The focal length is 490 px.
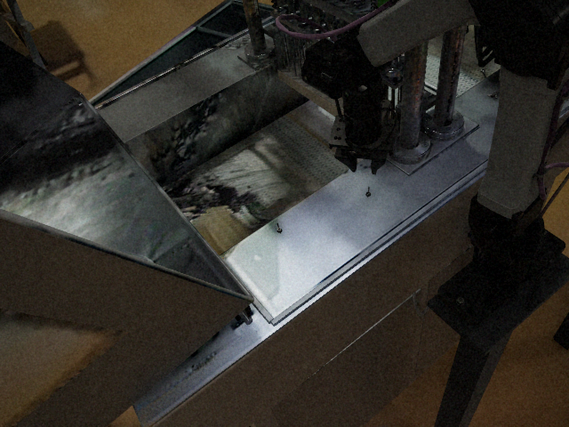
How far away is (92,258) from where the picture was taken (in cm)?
47.1

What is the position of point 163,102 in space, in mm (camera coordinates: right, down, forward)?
(-290, -264, 1164)

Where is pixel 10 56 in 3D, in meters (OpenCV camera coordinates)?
(-0.554, -0.317, 0.984)

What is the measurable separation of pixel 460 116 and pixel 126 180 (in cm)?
65.0

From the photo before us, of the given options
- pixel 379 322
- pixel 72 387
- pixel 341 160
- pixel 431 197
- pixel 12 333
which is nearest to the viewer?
pixel 12 333

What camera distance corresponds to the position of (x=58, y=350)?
52.4 cm

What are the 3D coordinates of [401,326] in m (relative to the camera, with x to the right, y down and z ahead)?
(0.265, 0.255, 1.104)

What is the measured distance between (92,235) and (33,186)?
0.23 m

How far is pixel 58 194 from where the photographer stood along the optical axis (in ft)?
3.16

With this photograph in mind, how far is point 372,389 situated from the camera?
1256 mm

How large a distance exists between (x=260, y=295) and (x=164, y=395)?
203 millimetres

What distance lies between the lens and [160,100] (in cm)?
117.2

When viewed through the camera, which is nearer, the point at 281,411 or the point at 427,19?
the point at 427,19

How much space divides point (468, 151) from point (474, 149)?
0.01m

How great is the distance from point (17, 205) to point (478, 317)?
88.3cm

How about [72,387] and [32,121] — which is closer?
[72,387]

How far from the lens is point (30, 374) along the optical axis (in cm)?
52.2

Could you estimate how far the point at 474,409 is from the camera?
3.587ft

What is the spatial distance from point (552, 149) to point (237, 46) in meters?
0.79

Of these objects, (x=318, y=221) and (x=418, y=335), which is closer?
(x=318, y=221)

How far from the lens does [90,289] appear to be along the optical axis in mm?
496

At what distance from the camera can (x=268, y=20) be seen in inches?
52.09

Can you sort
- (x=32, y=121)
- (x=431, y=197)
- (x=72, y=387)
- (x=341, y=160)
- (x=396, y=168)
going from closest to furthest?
1. (x=72, y=387)
2. (x=341, y=160)
3. (x=431, y=197)
4. (x=396, y=168)
5. (x=32, y=121)
